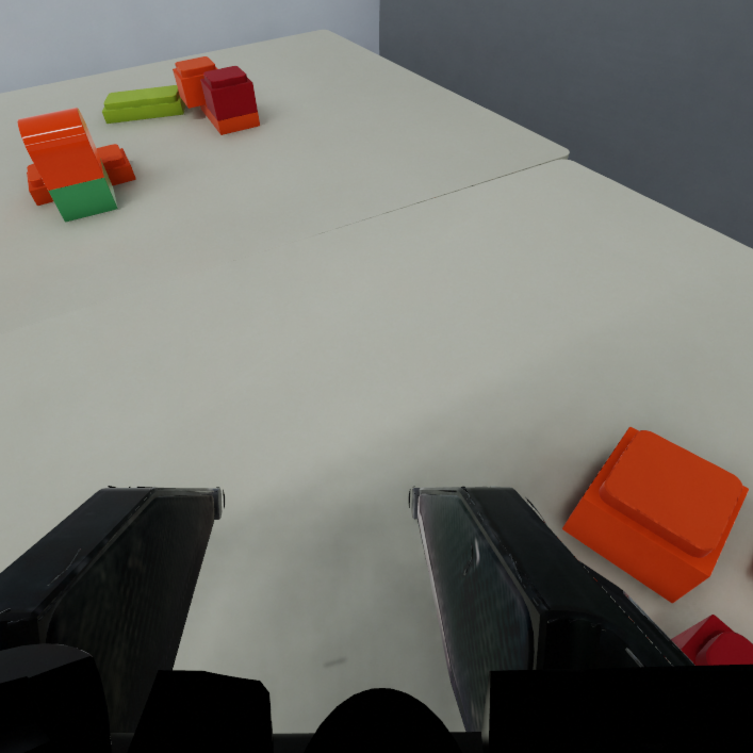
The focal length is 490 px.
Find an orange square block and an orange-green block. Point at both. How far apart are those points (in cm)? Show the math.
Orange square block: at (628, 507), depth: about 12.4 cm
Orange-green block: at (84, 192), depth: about 28.3 cm
Difference in the image plane: about 26.1 cm
Depth difference = 28.3 - 12.4 = 15.9 cm
Distance = sqrt(difference in the image plane^2 + depth difference^2) = sqrt(26.1^2 + 15.9^2) = 30.6 cm
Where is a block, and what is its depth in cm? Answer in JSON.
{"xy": [196, 85], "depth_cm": 36.9}
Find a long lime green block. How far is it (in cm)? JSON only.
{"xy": [168, 99], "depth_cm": 38.9}
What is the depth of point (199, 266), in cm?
25.1
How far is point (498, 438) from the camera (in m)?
0.17
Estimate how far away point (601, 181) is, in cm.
28.2
